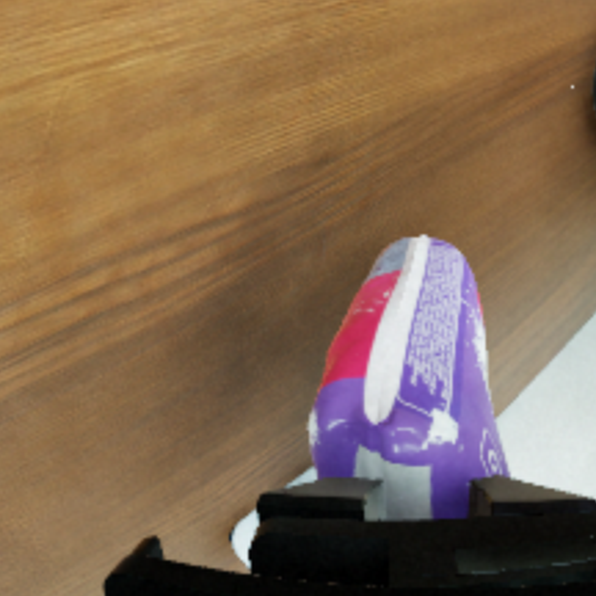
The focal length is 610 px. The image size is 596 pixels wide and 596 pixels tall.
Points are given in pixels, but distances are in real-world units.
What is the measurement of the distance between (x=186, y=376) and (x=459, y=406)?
0.508 ft

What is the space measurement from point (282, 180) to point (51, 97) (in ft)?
0.349

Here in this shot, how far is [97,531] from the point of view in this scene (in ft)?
0.936

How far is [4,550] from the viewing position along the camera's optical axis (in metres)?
0.249

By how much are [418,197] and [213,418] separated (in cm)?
15.7

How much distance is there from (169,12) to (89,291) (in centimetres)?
10.0

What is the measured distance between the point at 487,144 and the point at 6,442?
295 millimetres

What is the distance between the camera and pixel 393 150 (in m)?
0.282

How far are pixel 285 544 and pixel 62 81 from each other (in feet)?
0.453

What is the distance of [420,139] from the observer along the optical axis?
11.47 inches

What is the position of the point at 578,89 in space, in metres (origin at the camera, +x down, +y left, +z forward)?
(-0.146, -0.199, 0.382)

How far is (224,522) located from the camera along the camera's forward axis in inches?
14.17

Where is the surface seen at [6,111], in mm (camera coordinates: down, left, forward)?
(-48, 87, 159)

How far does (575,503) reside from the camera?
10.3cm

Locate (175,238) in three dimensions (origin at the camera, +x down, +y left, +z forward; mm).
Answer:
(-21, 46, 226)

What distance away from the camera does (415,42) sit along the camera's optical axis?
0.822 feet

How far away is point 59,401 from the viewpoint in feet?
0.754

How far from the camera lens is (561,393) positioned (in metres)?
0.651
